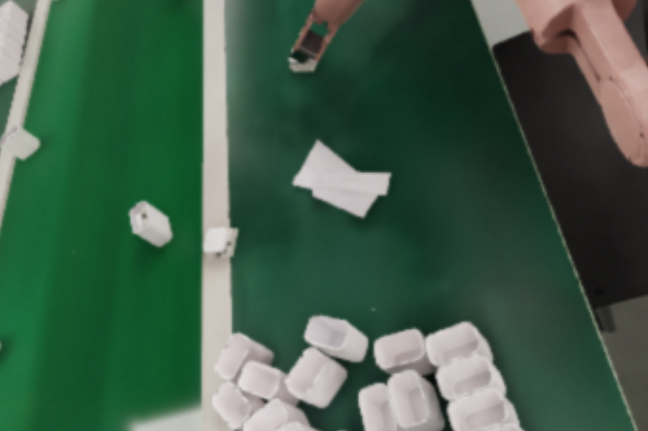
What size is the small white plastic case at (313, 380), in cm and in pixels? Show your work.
True size ≈ 4.3 cm
Edge pixels: (301, 400), (329, 358)
Apparent size = sqrt((329 - 301)^2 + (400 - 358)^2) = 50 px
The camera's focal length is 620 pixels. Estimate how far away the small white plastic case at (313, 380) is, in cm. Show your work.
Distance = focal length * true size / apparent size = 620 * 4.3 / 50 = 53.3 cm
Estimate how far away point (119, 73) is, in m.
1.055
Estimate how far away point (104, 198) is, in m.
0.908
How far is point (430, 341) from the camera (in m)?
0.520
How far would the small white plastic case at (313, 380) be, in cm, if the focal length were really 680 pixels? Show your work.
Distance = focal length * true size / apparent size = 680 * 4.3 / 50 = 58.5 cm
